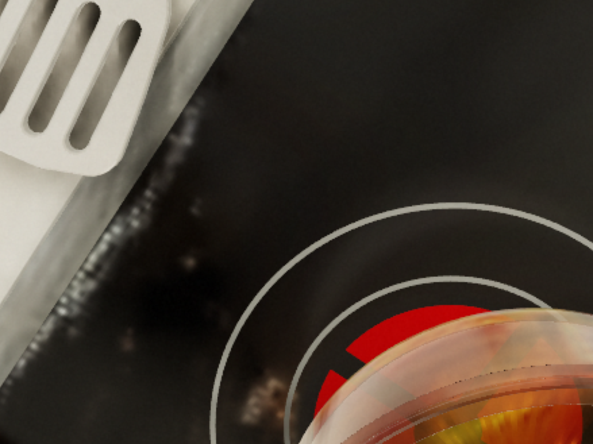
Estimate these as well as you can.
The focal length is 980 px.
Quick one: depth of pixel (65,228)?
About 7.1 inches.

Report the depth value at pixel (278,410).
About 7.3 inches.

Depth of pixel (274,154) from the viewer?
About 6.8 inches.

How far does the camera sit from pixel (134,30)?
About 6.9 inches.

